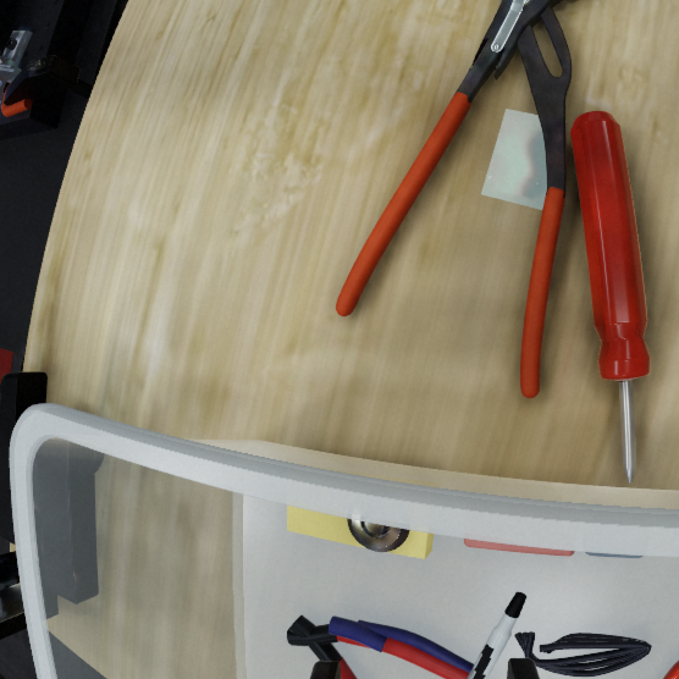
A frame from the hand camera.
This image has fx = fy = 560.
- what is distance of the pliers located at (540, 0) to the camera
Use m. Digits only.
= 0.239
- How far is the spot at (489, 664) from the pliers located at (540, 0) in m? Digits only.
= 0.346
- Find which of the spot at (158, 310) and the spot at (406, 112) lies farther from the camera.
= spot at (158, 310)
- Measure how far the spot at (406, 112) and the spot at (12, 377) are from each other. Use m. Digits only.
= 0.332
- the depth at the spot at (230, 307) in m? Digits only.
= 0.326
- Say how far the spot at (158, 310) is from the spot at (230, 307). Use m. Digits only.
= 0.058
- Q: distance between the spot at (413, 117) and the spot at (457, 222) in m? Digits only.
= 0.064
